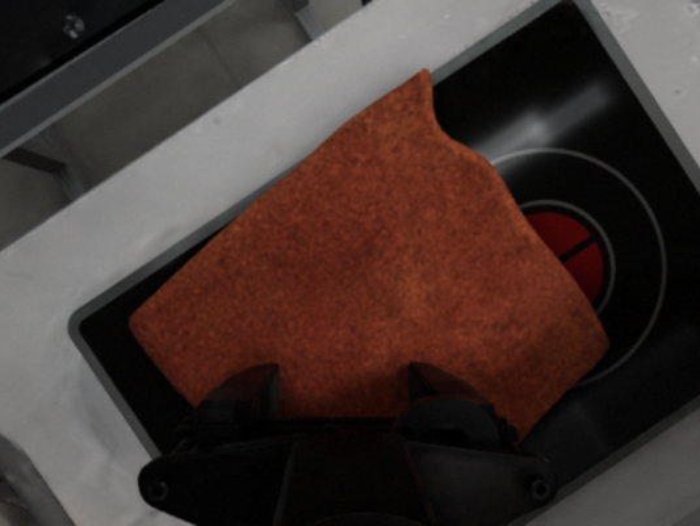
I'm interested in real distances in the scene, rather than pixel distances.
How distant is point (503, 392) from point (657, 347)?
75mm

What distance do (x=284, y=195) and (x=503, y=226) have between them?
3.63 inches

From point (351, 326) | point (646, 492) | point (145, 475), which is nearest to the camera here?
point (145, 475)

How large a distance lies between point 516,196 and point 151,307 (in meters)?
0.164

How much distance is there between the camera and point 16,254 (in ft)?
0.544

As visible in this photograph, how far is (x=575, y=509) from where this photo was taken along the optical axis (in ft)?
0.590

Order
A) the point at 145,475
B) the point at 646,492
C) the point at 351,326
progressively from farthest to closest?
the point at 646,492, the point at 351,326, the point at 145,475

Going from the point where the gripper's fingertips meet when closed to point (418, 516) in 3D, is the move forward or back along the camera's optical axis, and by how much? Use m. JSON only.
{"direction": "back", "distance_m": 0.093}

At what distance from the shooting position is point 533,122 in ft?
0.557

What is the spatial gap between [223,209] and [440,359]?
0.116 metres

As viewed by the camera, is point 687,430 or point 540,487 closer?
point 540,487

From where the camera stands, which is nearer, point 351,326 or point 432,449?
point 432,449

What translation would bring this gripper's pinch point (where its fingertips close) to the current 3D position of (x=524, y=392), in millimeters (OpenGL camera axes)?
(76, -2, -4)

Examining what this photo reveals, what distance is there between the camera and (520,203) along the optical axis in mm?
170

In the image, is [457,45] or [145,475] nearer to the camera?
[145,475]

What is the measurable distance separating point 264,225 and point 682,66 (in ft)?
0.671

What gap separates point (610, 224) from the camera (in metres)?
0.172

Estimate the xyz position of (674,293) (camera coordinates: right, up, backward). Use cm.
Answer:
(14.4, -1.4, -17.4)

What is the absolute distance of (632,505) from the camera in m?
0.181

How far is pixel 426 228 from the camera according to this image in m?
0.158

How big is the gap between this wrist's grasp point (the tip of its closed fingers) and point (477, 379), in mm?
56

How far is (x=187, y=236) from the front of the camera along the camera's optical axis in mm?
163

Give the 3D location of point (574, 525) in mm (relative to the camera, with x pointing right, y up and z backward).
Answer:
(104, -122, -180)

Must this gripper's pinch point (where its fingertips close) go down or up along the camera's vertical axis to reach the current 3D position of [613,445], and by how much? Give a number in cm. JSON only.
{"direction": "down", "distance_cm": 2.9}

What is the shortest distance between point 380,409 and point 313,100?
0.457 ft

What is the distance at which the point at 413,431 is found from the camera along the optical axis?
99 millimetres

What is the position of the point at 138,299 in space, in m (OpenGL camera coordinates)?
(-0.093, -0.016, -0.162)
